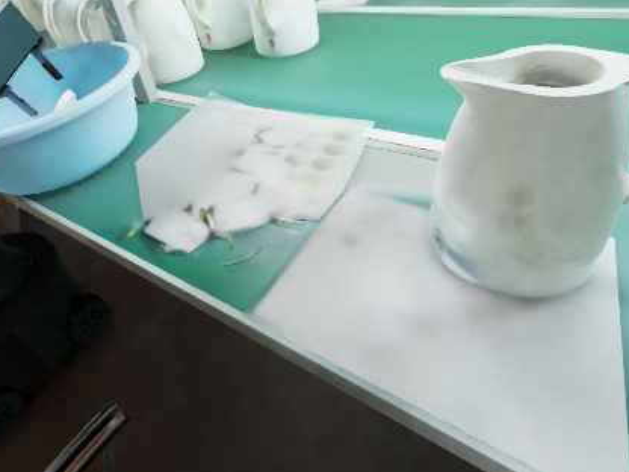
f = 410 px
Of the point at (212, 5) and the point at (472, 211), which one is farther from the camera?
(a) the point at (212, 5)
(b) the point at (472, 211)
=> (a) the point at (212, 5)
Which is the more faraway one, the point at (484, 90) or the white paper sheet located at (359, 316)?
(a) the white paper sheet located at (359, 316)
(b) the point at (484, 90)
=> (a) the white paper sheet located at (359, 316)
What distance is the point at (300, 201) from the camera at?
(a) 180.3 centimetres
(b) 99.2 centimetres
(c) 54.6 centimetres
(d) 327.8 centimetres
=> (c) 54.6 centimetres
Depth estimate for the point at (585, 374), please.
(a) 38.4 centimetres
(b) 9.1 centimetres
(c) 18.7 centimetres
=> (a) 38.4 centimetres
